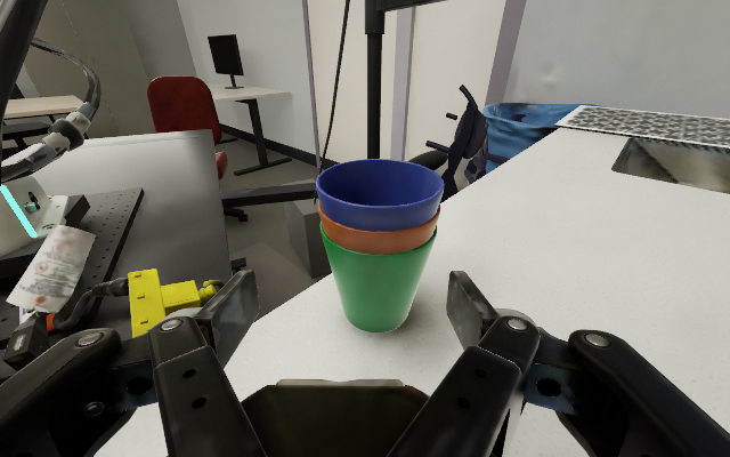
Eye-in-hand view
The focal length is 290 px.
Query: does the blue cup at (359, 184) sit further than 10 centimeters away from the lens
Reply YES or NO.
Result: YES
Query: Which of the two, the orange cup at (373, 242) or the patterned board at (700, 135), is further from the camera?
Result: The patterned board is farther.
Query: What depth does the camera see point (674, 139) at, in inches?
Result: Somewhere near 26.1 inches.
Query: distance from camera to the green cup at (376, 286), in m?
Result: Around 0.175 meters.
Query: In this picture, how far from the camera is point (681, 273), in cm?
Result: It's about 27.1 centimeters away.
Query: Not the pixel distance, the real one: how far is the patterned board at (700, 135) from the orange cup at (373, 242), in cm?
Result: Close to 98.2 centimeters.
